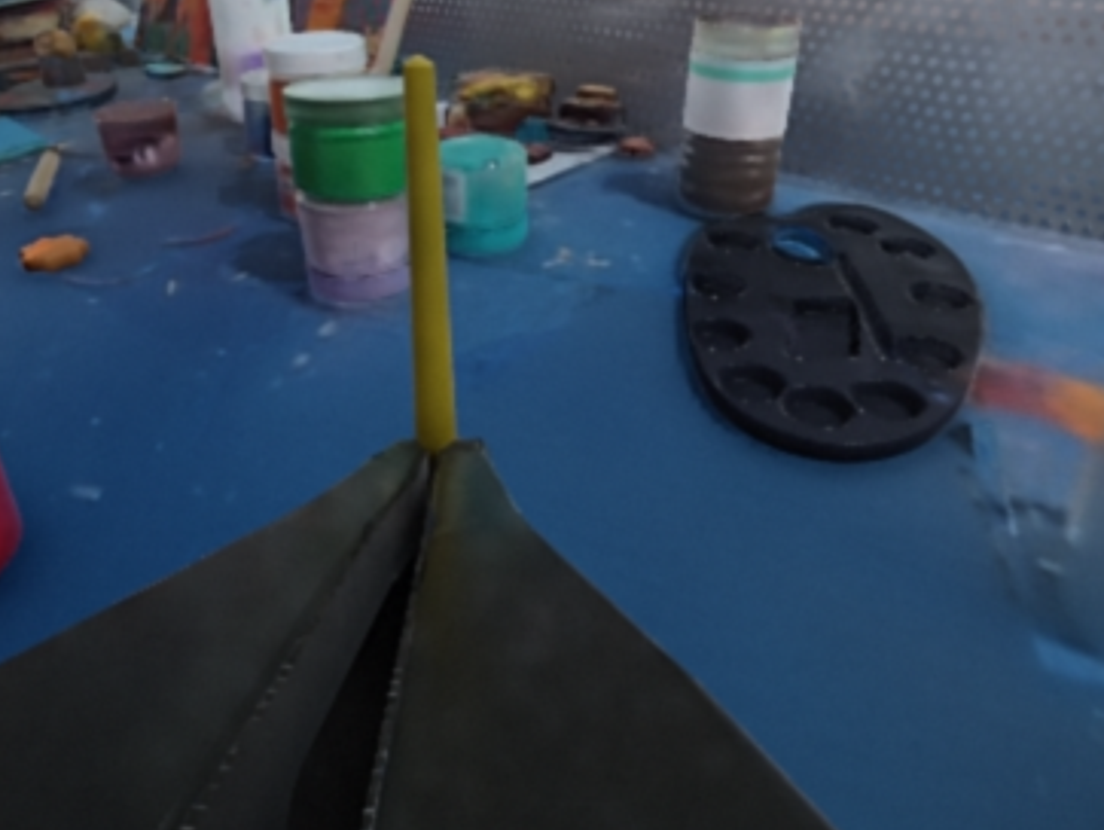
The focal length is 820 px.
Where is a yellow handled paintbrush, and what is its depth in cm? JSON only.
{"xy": [437, 328], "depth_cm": 9.2}
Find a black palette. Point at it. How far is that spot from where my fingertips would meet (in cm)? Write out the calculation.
Where the fingertips would meet: pixel (438, 485), depth ≈ 10.4 cm
Black palette: pixel (852, 337), depth ≈ 38.4 cm
Forward = object depth − fingertip depth = 38.4 − 10.4 = 28.0 cm
Right of the fingertips ≈ 16.8 cm
Down from the fingertips ≈ -0.6 cm
Straight-line distance = √(forward² + right² + down²) = √(28.0² + 16.8² + (-0.6)²) = 32.7 cm
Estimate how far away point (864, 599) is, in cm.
25.4
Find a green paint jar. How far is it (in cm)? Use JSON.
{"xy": [336, 169], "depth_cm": 39.0}
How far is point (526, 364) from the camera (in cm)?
37.5
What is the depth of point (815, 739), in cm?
21.4
